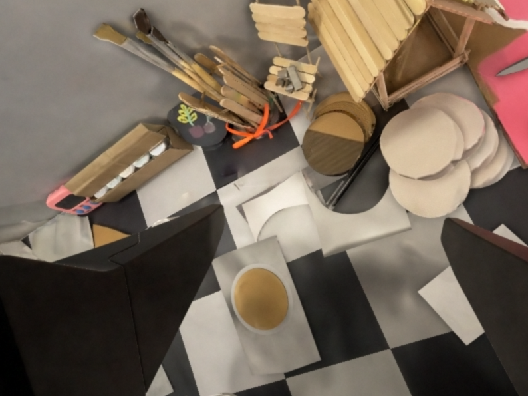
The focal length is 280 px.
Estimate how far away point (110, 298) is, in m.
0.056
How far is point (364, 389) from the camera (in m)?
0.324
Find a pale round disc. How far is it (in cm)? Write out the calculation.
Position in the image: (466, 122)
Edges: (430, 94), (479, 146)
Size in pixels = sqrt((479 - 430)^2 + (146 - 94)^2) = 71 px
Real size: about 7.2 cm
Distance from the camera = focal length * real size / size in pixels = 280 * 7.2 / 71 = 28.4 cm
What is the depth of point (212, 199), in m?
0.407
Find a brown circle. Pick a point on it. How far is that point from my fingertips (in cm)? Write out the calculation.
Where the fingertips would meet: at (332, 224), depth: about 11.0 cm
Brown circle: at (337, 99), depth: about 34.0 cm
Ahead = object depth - fingertip depth = 34.0 - 11.0 = 23.0 cm
Right of the fingertips: about 2.8 cm
Down from the fingertips: about -10.1 cm
Straight-line distance = sqrt(ahead^2 + right^2 + down^2) = sqrt(23.0^2 + 2.8^2 + (-10.1)^2) = 25.3 cm
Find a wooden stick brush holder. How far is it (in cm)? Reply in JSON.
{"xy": [266, 112], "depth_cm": 35.8}
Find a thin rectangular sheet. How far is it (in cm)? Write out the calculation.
Position in the image: (275, 354)
Edges: (243, 247), (287, 371)
Size in pixels = sqrt((287 - 243)^2 + (371 - 247)^2) = 132 px
Real size: about 16.4 cm
Distance from the camera = focal length * real size / size in pixels = 280 * 16.4 / 132 = 34.8 cm
